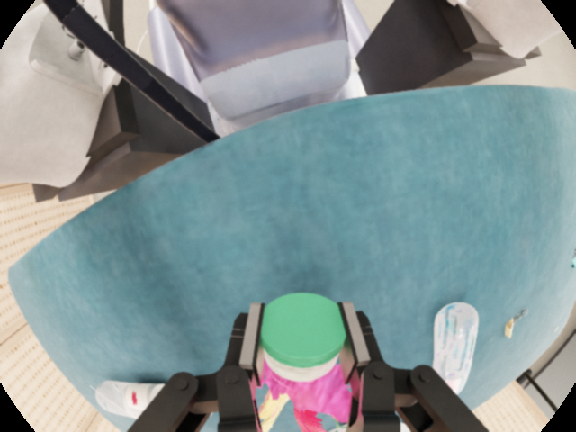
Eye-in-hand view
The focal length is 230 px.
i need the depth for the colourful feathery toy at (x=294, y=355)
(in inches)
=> 3.1 in.
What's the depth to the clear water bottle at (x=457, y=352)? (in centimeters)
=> 16.0 cm.
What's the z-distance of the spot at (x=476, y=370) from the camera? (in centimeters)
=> 24.3 cm.
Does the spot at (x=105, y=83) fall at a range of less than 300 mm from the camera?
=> Yes.
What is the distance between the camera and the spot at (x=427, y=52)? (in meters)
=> 0.212 m.
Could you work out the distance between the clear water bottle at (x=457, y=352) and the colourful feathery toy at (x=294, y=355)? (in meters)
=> 0.209 m.
